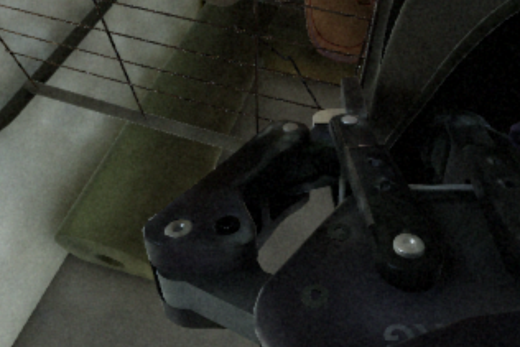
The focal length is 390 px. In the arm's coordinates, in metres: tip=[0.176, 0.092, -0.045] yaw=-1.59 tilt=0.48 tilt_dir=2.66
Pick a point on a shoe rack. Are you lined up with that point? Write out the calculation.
Shoe rack: at (27, 91)
Spot straight below the gripper: (381, 92)
Gap right in the image ≈ -0.316 m
Gap up in the image ≈ -0.144 m
Image right, in the arm's axes = (cos(yaw), sin(yaw)) = (cos(-1.59), sin(-1.59)) = (-0.019, -1.000)
Image up, in the arm's axes = (-sin(yaw), cos(yaw)) = (1.000, -0.019)
Move = gap right · image right + gap up · image up = -0.316 · (-0.019, -1.000) + (-0.144) · (1.000, -0.019) = (-0.138, 0.319) m
Target = tip + move = (0.176, 0.092) + (-0.138, 0.319) = (0.038, 0.411) m
Length of the move = √((-0.138)² + 0.319²) = 0.348 m
Lined up (within 0.02 m)? 0.348 ≥ 0.02, so no
